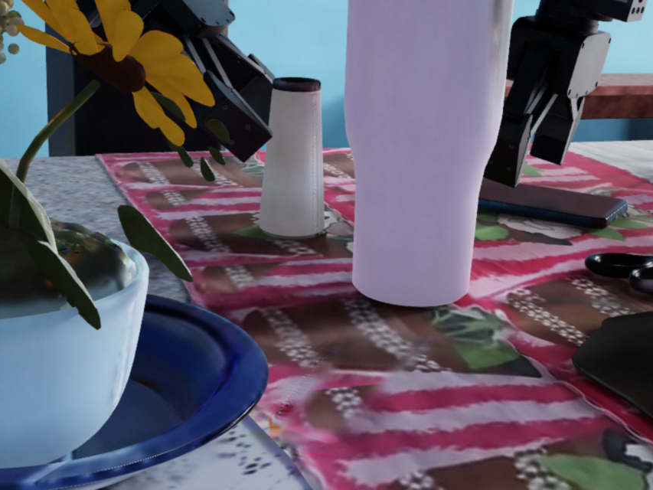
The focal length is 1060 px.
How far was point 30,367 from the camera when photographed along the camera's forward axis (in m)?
0.343

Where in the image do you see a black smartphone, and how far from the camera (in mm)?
(547, 197), 824 mm

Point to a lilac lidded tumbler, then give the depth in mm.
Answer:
(410, 146), 556 mm

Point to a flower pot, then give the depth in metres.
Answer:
(65, 365), 0.352 metres

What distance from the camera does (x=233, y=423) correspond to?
15.27 inches

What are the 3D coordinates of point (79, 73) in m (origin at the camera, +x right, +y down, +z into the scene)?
(-0.227, -0.158, 0.972)

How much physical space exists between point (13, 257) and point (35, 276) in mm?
16

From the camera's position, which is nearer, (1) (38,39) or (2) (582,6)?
(1) (38,39)

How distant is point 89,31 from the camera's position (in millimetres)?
383

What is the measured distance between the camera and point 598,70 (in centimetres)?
80.8

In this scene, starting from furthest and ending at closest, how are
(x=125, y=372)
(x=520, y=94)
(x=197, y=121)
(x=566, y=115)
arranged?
(x=566, y=115) > (x=520, y=94) > (x=197, y=121) > (x=125, y=372)

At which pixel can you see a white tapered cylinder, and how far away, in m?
[285, 214], 0.705 m

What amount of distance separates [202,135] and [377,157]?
19.23 inches

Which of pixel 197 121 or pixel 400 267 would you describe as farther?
pixel 197 121

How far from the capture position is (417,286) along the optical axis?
0.585 m

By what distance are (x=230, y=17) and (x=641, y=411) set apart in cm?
40.0

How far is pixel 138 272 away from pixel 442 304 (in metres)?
0.237

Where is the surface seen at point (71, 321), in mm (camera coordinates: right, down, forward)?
(-84, 25, 347)

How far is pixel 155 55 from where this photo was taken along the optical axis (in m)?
0.387

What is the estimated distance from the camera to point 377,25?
1.795 ft

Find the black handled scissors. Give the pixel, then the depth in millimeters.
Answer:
[642,268], 654 millimeters

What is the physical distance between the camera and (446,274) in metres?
0.588
